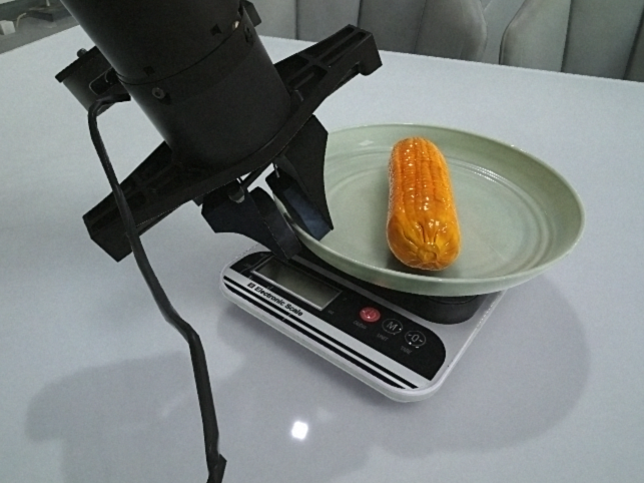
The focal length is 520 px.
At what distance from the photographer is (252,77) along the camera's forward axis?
0.676 feet

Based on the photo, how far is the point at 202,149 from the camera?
216mm

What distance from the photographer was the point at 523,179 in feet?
1.229

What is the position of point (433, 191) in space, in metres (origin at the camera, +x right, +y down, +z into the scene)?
(0.062, -0.028, 0.292)

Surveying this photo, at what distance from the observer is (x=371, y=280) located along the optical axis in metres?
0.276

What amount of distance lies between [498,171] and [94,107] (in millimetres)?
286

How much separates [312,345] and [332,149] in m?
0.170

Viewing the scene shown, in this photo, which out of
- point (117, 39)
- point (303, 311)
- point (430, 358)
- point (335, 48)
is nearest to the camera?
point (117, 39)

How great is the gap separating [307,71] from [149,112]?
3.08 inches

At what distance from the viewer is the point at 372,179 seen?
0.382 metres

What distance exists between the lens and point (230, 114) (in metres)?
0.206

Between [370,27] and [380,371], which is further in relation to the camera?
[370,27]

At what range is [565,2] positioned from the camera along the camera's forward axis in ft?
3.079

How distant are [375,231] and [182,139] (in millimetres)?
150

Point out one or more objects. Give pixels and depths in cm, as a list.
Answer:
- corn (410,171): 31.4 cm

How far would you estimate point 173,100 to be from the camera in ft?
0.648

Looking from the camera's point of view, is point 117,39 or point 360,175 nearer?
point 117,39

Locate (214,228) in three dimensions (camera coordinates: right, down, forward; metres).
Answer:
(-0.049, -0.006, 0.241)
